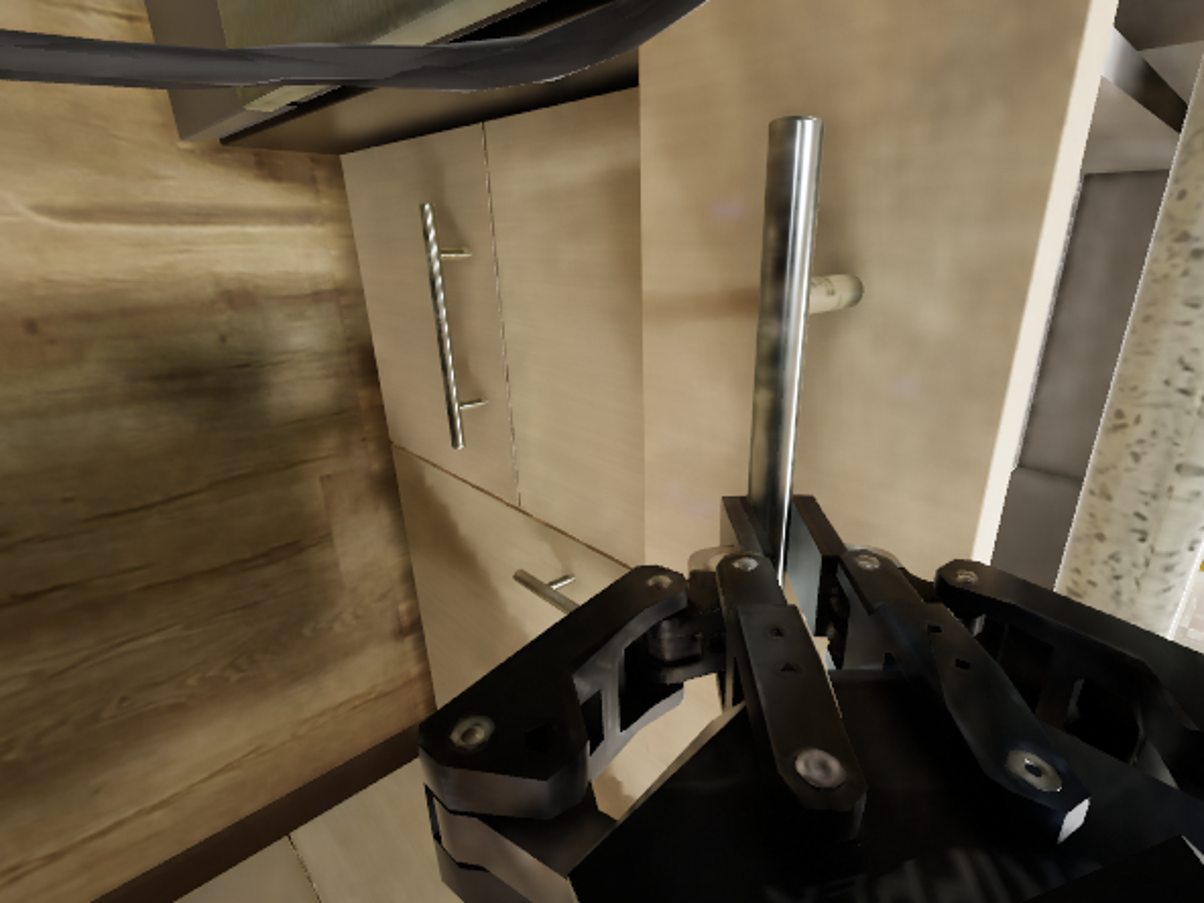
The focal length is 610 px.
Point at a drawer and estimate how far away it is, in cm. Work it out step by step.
Pixel: (460, 367)
Endpoints: (412, 138), (443, 467)
Span in the image = √((443 - 412)² + (467 - 138)²) = 330 px
True span ≈ 31.2 cm
Depth = focal length × true span / span in the image = 610 × 31.2 / 330 = 57.7 cm
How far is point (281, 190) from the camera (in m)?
0.709
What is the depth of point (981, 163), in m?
0.135
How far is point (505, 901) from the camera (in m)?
0.086
